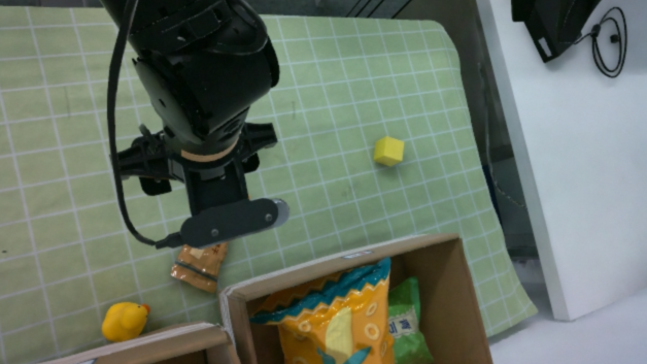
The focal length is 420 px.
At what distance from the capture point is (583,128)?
90.3 centimetres

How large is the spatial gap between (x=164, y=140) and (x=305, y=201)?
32.9cm

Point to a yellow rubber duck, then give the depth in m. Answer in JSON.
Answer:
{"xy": [129, 324], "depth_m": 0.473}

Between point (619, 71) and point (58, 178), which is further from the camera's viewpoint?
point (619, 71)

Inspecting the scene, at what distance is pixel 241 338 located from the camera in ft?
1.447

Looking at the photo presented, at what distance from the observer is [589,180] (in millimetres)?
879

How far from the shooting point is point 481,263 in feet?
2.472

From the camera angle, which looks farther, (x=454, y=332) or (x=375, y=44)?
(x=375, y=44)

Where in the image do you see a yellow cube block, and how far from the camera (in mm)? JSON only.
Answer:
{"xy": [384, 156], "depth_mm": 668}

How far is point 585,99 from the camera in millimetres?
925

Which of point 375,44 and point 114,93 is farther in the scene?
point 375,44

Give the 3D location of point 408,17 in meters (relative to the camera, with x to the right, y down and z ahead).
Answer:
(0.305, -0.591, 1.500)

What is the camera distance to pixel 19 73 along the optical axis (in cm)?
50.9

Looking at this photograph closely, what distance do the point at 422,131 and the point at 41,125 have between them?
1.893 feet

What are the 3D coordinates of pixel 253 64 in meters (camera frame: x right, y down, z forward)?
(-0.038, -0.064, 0.228)

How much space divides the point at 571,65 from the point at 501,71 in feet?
0.669

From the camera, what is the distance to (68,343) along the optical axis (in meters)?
0.479

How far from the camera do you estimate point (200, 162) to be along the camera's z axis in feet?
1.053

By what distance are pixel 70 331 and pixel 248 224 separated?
30.5 centimetres
